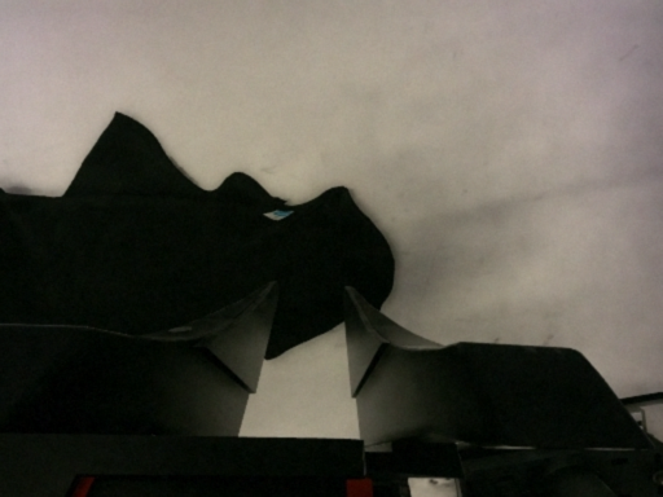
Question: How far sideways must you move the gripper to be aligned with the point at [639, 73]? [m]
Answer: Roughly 0.294 meters right.

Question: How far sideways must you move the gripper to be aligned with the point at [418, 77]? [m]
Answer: Roughly 0.094 meters right.

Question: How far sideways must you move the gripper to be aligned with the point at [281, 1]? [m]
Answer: Roughly 0.036 meters left.

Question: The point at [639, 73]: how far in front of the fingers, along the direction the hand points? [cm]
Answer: About 17.9 centimeters.

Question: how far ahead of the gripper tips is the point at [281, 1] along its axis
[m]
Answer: Approximately 0.229 meters.

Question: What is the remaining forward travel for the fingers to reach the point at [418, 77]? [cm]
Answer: Still 18.2 centimeters.

